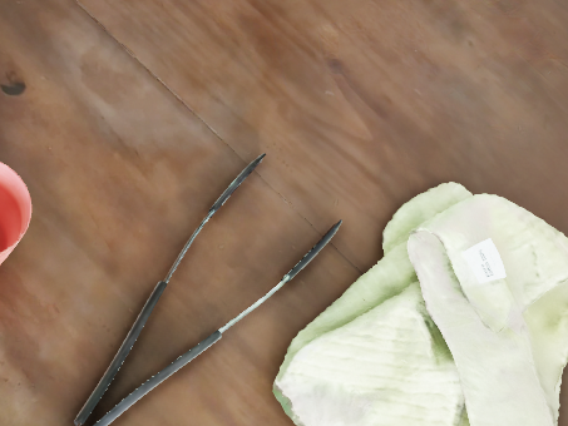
spatial distance the spot at pixel (44, 315) to the yellow-green cloth at (418, 345)	28.7 cm
sensor-to-spot at pixel (166, 356) distance	80.6 cm
the spot at pixel (73, 391) or the spot at pixel (342, 191) in front	the spot at pixel (73, 391)
range to the yellow-green cloth at (418, 345)	82.1 cm
the spot at pixel (4, 226) distance from the spot at pixel (423, 65)	42.4 cm
the spot at pixel (423, 65) behind the spot at pixel (28, 82) (depth)	13.9 cm
the spot at pixel (44, 315) depth estimate	78.5 cm
est. distance the spot at pixel (342, 191) to the spot at pixel (73, 391)	28.9 cm
